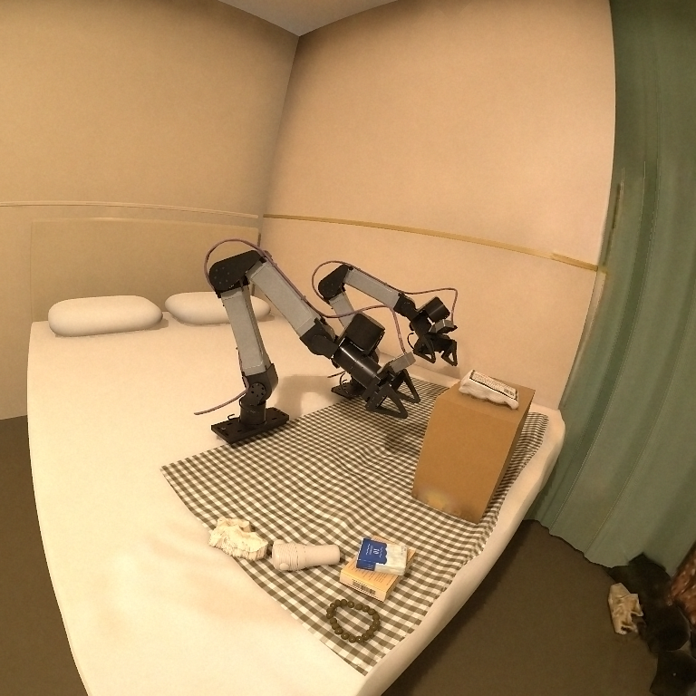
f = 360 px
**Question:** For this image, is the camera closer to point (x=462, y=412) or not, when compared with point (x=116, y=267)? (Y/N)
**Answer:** Y.

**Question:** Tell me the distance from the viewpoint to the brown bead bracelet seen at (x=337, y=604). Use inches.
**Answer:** 16.1

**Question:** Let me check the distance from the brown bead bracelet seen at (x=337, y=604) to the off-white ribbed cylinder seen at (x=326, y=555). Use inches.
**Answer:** 3.4

